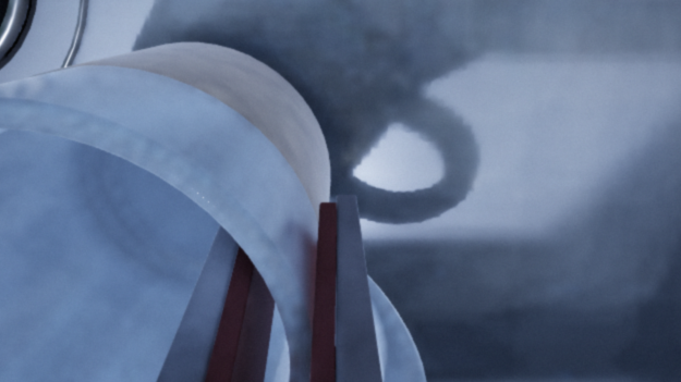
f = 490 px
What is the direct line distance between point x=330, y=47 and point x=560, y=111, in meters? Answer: around 0.076 meters
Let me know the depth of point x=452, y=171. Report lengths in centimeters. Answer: around 16.5 centimeters
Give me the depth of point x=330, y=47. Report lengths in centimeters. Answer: around 15.2 centimeters
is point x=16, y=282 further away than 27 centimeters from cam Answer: no
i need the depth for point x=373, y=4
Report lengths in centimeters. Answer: around 14.8 centimeters
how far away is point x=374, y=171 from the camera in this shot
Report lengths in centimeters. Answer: around 16.6 centimeters
